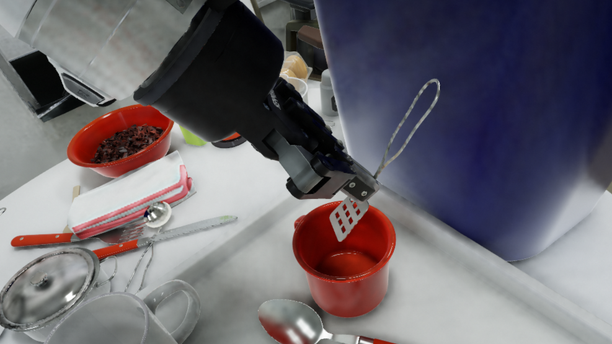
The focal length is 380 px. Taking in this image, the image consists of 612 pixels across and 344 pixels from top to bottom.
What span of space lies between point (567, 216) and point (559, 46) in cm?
20.7

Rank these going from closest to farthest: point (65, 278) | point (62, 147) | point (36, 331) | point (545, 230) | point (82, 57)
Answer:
point (82, 57)
point (545, 230)
point (36, 331)
point (65, 278)
point (62, 147)

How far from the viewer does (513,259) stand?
0.38 meters

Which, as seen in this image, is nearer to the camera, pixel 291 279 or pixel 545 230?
pixel 545 230

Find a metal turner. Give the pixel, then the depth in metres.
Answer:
(341, 238), 0.311 metres

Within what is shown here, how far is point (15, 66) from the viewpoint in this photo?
3.505ft

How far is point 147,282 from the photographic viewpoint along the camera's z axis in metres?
0.43

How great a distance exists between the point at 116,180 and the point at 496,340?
1.687 feet

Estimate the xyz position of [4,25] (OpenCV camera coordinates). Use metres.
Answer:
(-0.124, -0.061, 0.156)

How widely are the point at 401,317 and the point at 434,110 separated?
0.639 feet

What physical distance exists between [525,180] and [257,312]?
27.5 centimetres

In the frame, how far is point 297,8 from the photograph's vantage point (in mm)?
1335

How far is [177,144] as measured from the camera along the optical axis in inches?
25.13

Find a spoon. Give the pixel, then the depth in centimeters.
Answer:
[297, 328], 35.7 centimeters

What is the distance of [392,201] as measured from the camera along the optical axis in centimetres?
43.5

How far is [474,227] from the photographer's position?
36.5cm

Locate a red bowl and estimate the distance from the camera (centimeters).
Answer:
(110,156), 58.7 centimeters

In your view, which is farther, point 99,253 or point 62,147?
point 62,147

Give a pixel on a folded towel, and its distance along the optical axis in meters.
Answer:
[148, 188], 0.516 meters

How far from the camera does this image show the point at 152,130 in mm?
630

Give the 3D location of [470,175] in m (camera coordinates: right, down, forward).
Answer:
(0.143, 0.003, 0.325)
